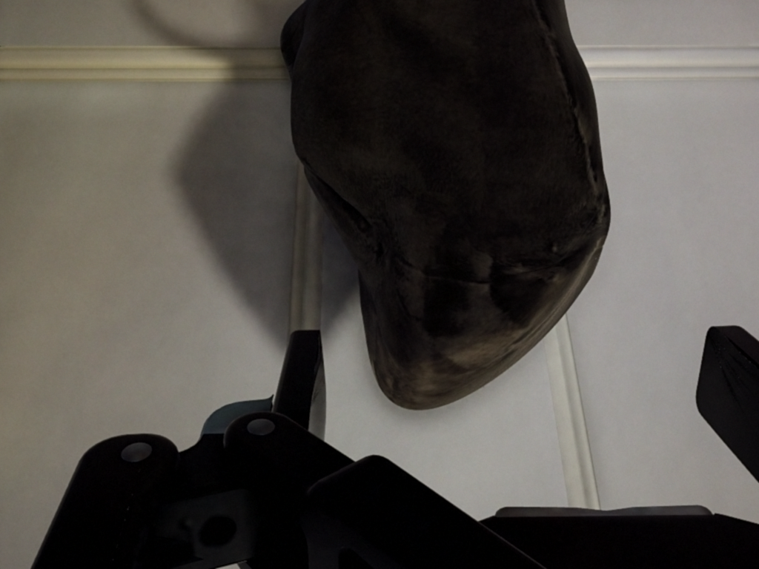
### left/right distance from the fingertips to the brown hat located at 395,131
2.4 centimetres left.

### Aligning with the spot at pixel 518,475. Lateral correction? Vertical correction?
2.4 centimetres right / 8.8 centimetres down.

### In the wrist camera image, what side-to-side and up-down translation aligns the tool tip with the spot at pixel 185,371?
11.0 centimetres left / 6.6 centimetres down.

### sideways move needed to align with the spot at pixel 161,143?
13.9 centimetres left.

### Up or down in my own frame, to aim at the brown hat located at 395,131?
Up.

### As viewed from the wrist camera, by how much is the spot at pixel 161,143 above or below the gripper's line?
1.4 centimetres up.

